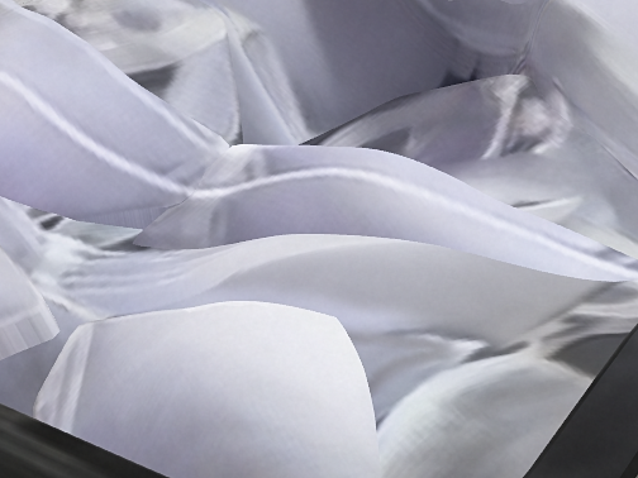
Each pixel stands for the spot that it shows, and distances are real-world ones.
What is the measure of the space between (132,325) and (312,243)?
0.157ft

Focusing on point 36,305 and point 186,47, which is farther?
point 186,47

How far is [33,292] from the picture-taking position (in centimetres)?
47.6

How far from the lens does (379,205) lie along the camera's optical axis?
482 millimetres

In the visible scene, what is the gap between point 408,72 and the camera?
0.62 meters

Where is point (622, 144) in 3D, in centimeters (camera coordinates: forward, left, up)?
(54.3, -8.0, 2.5)

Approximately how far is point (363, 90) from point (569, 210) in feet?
0.38

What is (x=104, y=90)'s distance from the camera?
531mm

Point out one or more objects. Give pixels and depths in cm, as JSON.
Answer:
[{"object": "pale lavender curved fabric", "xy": [71, 156], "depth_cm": 52.7}]

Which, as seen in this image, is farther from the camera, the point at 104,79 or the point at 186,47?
the point at 186,47

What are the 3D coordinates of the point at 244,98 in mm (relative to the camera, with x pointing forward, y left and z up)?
(617, 22, 42)

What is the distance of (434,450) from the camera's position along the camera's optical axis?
1.388ft

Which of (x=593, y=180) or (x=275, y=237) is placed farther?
(x=593, y=180)

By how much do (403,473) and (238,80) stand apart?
0.22 meters

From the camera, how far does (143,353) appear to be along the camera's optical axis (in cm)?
44.1

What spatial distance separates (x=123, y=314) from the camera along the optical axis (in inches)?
19.25

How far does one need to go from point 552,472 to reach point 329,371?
0.14 meters

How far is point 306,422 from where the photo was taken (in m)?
0.42
